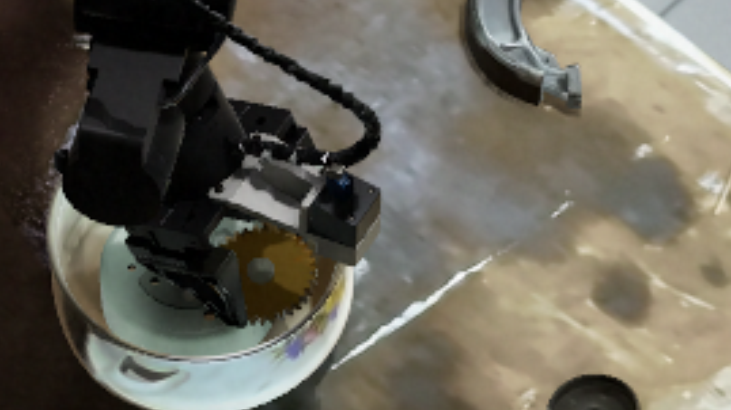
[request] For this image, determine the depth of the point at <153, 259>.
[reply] The point at <153, 259> sits about 2.87m away.
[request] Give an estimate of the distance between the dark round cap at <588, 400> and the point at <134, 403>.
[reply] I'd say 0.26m.
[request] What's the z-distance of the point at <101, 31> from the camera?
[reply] I'd estimate 2.78m.
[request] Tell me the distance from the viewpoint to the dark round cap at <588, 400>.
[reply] The camera is 2.95m from the dark round cap at <588, 400>.
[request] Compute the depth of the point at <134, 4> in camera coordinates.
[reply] About 2.74m.
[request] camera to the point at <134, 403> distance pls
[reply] Its depth is about 2.92m.
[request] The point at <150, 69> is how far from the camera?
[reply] 2.76m from the camera.
